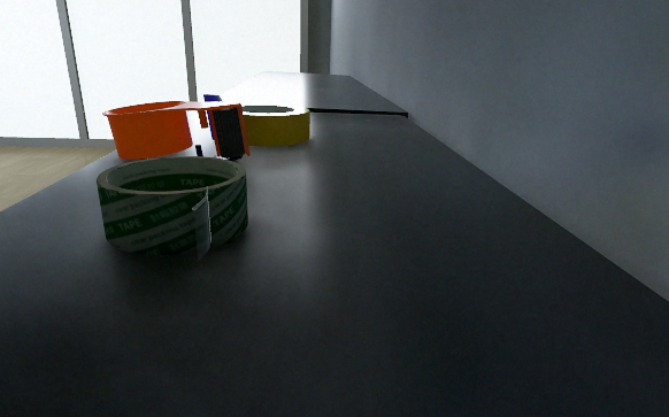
the surface at (531, 238) depth - 11.3 inches
the surface at (531, 273) depth - 9.4 inches
the surface at (177, 373) depth - 6.3 inches
the surface at (290, 148) depth - 20.3 inches
the surface at (143, 416) depth - 5.6 inches
the surface at (181, 271) depth - 9.1 inches
